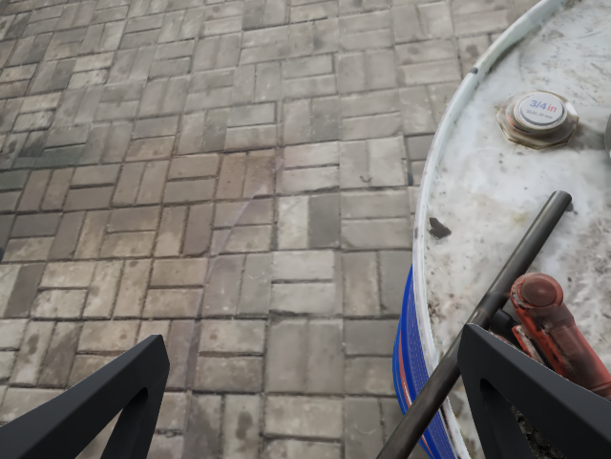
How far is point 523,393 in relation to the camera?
3.07 inches

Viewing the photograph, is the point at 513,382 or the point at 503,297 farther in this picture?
the point at 503,297

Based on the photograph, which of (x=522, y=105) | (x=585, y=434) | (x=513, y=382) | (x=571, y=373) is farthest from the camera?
(x=522, y=105)

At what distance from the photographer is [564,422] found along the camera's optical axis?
2.61 inches

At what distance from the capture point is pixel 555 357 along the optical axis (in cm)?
17.6

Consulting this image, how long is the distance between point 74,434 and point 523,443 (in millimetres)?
99

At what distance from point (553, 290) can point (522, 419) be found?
6.9 centimetres

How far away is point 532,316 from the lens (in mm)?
182

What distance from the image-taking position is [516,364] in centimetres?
8.1

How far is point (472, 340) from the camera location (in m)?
0.102

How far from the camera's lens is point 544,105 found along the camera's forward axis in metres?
0.266

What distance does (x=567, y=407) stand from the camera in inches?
2.58

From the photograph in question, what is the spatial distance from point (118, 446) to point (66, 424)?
0.099ft

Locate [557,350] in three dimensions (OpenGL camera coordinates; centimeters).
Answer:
(11.9, -5.7, -17.5)

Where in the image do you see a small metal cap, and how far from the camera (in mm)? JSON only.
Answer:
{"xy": [539, 119], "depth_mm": 262}

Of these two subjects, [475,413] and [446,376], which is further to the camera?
[446,376]

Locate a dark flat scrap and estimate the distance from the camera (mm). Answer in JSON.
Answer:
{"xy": [437, 230], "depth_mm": 255}

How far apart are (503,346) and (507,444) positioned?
0.91 inches

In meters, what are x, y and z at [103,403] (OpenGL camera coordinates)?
(-0.044, -0.038, -0.081)
